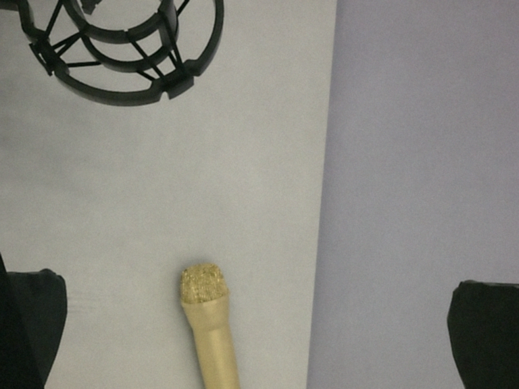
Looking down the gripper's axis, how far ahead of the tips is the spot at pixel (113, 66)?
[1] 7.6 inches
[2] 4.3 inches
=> [1]
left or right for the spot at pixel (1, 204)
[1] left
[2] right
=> [1]
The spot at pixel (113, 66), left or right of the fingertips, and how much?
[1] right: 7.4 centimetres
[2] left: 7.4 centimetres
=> [2]
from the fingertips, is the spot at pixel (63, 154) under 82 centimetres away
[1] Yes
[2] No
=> [1]
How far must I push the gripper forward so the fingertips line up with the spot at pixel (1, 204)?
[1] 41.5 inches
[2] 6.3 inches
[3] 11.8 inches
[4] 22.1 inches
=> [3]
